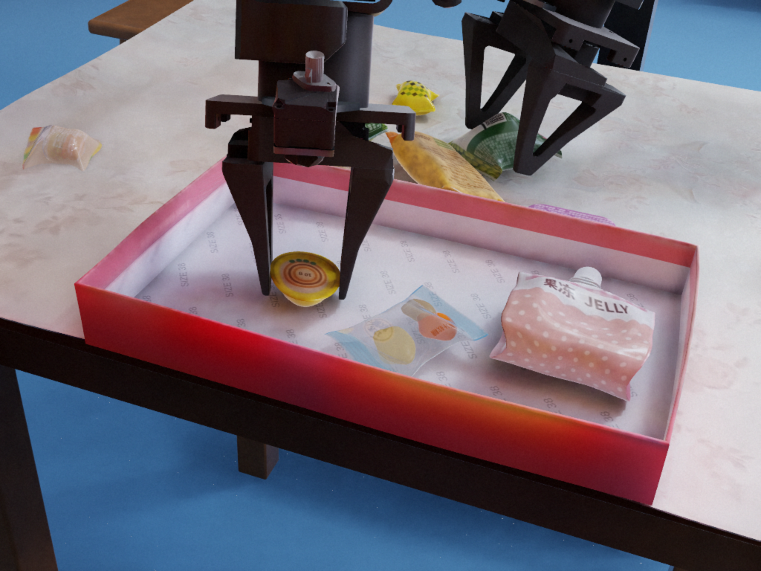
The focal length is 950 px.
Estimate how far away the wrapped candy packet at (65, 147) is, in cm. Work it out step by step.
Real size ≈ 4.9 cm
Edges: (26, 146), (100, 148)
Size in the image = √((100 - 26)² + (148 - 146)²) = 74 px
Depth = focal length · real size / size in the image = 950 · 4.9 / 74 = 62.9 cm
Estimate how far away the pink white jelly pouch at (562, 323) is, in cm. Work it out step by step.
Real size ≈ 7.1 cm
Edges: (505, 305), (650, 352)
Size in the image = √((650 - 505)² + (352 - 305)²) = 152 px
Depth = focal length · real size / size in the image = 950 · 7.1 / 152 = 44.4 cm
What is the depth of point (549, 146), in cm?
61.8
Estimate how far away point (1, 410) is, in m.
0.64
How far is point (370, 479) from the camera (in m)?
1.21
